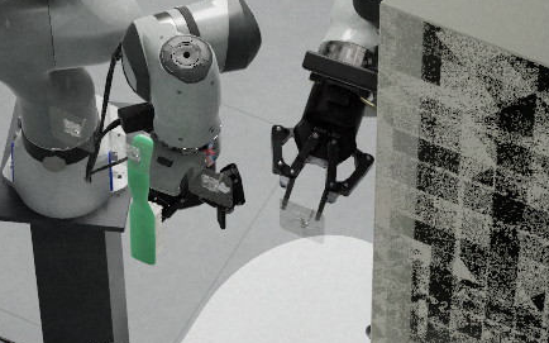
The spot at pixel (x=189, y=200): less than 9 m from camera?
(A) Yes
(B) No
(A)
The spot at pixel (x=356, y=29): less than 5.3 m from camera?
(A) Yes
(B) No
(A)
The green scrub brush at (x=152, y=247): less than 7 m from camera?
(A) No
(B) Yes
(B)
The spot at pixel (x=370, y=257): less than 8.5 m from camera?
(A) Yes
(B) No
(A)
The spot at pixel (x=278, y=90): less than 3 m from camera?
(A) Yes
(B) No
(B)
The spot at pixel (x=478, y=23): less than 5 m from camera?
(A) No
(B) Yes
(B)
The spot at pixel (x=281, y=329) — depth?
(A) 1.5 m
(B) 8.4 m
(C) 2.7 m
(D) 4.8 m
(D)
